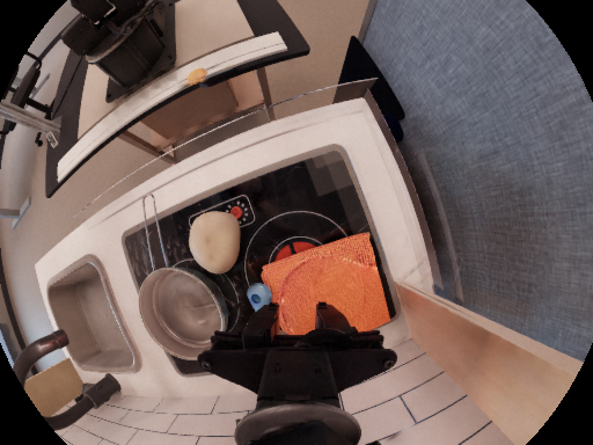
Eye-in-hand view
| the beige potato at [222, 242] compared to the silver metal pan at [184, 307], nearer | the beige potato |
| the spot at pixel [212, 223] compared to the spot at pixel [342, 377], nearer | the spot at pixel [342, 377] |
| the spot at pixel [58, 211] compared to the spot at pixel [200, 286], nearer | the spot at pixel [200, 286] |
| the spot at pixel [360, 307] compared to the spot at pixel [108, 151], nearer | the spot at pixel [360, 307] |
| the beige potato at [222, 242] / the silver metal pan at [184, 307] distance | 0.101 meters |
